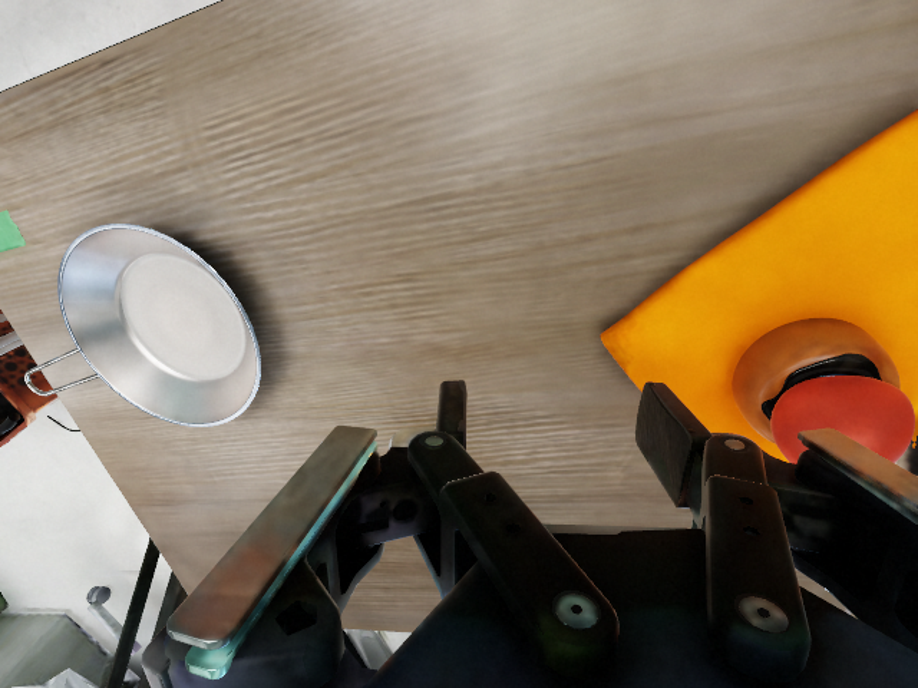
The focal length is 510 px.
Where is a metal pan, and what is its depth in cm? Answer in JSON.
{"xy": [164, 307], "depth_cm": 33.1}
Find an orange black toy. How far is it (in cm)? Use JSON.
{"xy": [808, 349], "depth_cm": 21.1}
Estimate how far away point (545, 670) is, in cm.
6.9
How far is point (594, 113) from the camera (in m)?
0.226
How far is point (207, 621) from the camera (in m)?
0.069
